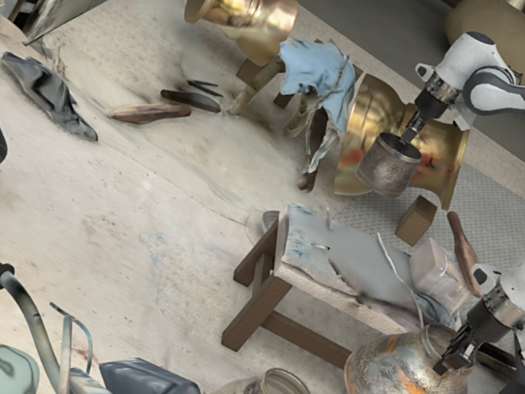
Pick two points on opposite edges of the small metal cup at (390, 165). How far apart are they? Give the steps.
Real size ~ 12.4 cm
Endpoints: (366, 151), (411, 178)
Size in pixels = sqrt((411 - 366)**2 + (178 - 151)**2) = 52 px
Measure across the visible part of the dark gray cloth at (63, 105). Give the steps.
Real size ~ 33.0 cm
Endpoints: (12, 52), (98, 141)
Size in pixels = sqrt((98 - 12)**2 + (141 - 52)**2) = 124 px
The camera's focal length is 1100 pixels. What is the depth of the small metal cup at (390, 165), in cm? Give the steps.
Depth = focal length * real size / size in pixels = 1100 * 12.4 / 52 = 262.3 cm
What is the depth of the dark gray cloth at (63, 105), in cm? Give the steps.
Depth = focal length * real size / size in pixels = 1100 * 33.0 / 124 = 292.7 cm
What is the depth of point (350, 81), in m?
3.253
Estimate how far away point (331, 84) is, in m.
3.173
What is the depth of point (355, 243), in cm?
255.8
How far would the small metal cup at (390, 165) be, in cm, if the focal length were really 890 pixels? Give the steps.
Depth = focal length * real size / size in pixels = 890 * 12.4 / 52 = 212.2 cm
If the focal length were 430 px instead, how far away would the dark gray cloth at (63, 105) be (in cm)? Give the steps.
Depth = focal length * real size / size in pixels = 430 * 33.0 / 124 = 114.4 cm
